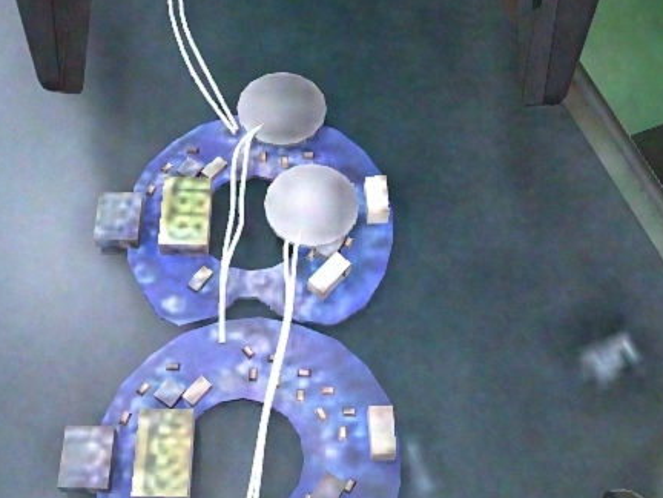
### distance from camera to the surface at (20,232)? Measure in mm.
169

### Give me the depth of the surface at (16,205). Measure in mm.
172

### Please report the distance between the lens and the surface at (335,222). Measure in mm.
167

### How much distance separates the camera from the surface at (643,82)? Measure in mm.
1152

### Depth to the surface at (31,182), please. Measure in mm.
174

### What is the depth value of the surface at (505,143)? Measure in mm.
183

